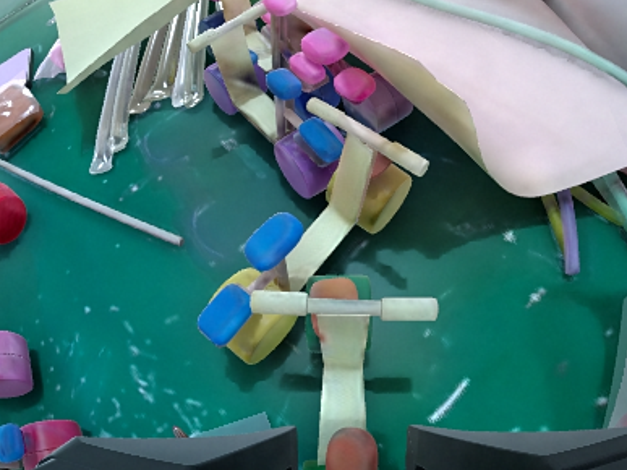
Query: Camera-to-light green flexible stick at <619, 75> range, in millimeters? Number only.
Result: 176
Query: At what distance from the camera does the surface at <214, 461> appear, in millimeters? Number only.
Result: 42
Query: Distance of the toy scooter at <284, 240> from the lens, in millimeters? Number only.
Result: 129
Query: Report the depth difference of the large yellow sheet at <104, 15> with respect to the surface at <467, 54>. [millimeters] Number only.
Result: 58
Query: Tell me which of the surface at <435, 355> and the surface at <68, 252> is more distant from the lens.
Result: surface at <68, 252>
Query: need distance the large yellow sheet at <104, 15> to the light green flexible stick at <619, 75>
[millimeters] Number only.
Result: 394
